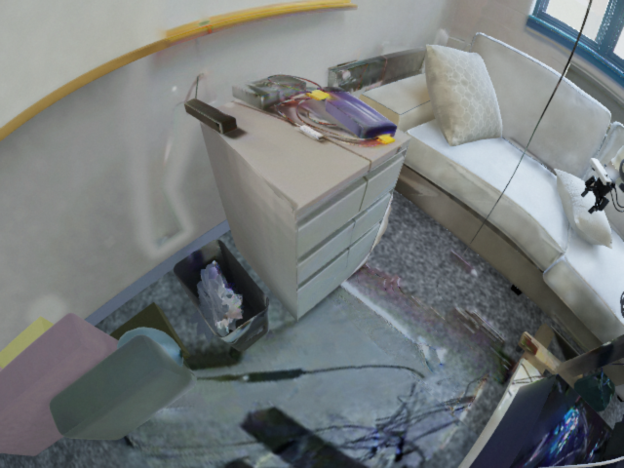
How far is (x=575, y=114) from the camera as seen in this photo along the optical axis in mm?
957

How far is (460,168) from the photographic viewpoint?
41.67 inches

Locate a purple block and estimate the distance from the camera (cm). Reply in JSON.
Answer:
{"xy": [334, 97], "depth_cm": 73.1}

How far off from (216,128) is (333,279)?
26.04 inches

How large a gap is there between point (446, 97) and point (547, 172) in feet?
2.567

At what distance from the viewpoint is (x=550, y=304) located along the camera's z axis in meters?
1.004

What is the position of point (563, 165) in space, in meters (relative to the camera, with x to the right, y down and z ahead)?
(1.353, -0.370, 1.112)

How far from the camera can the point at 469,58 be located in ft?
3.436

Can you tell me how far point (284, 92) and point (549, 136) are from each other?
139.0 cm

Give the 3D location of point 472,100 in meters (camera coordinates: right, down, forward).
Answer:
(0.702, -0.582, 1.038)

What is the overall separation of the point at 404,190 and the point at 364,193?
787 millimetres

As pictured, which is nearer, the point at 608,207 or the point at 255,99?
the point at 255,99

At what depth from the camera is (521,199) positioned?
3.118 feet

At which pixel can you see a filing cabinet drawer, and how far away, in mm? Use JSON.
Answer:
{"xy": [329, 215], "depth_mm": 665}

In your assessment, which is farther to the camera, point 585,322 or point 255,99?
point 585,322

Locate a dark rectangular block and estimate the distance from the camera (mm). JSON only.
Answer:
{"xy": [229, 124], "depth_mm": 659}

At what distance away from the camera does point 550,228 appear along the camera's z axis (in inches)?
34.85

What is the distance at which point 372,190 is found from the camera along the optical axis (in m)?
0.751

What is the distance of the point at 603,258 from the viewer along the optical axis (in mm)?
807
